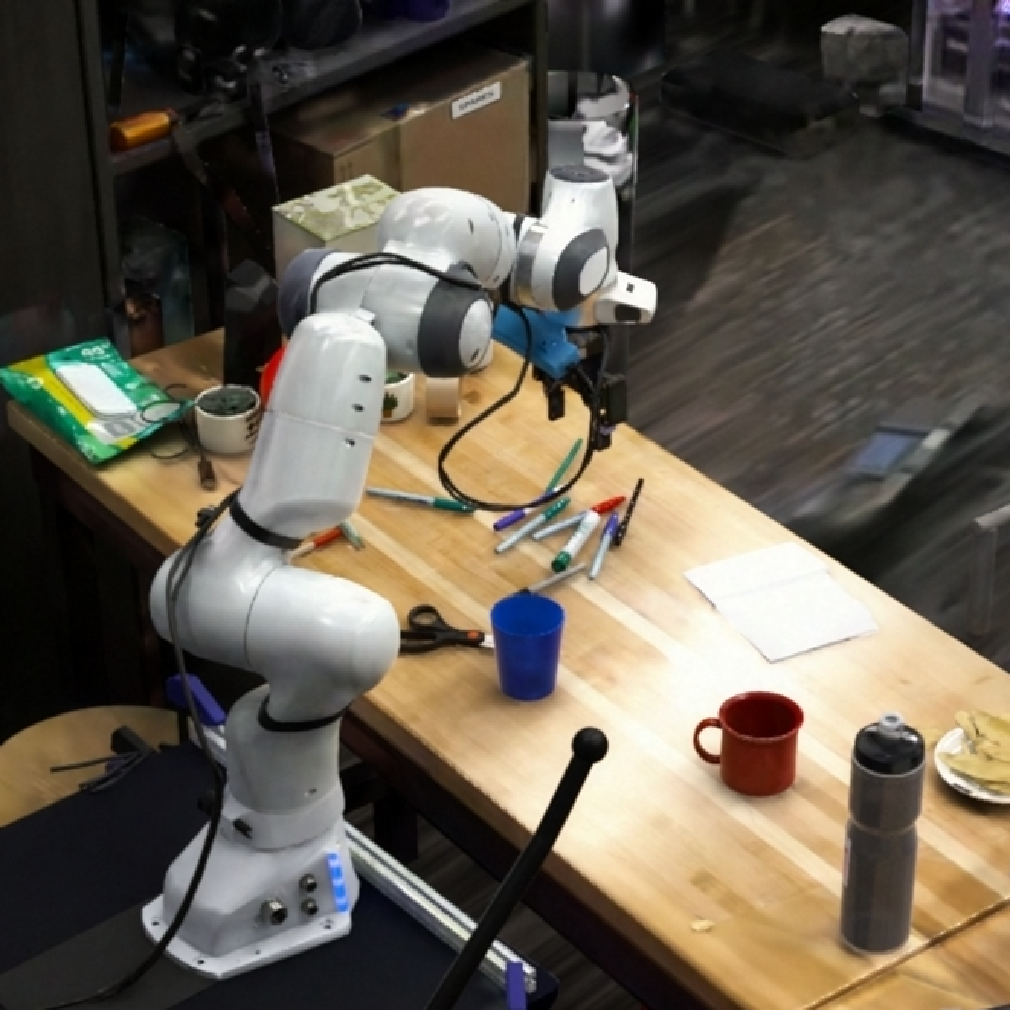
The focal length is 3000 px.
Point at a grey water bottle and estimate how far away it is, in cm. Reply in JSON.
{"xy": [885, 852], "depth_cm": 286.3}
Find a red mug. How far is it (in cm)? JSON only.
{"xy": [755, 762], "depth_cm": 311.8}
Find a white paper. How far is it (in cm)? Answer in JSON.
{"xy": [754, 586], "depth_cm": 347.7}
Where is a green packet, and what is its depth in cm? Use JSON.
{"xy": [99, 414], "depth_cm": 373.8}
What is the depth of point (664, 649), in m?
3.377
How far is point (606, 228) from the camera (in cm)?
334.8
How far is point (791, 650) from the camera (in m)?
3.365
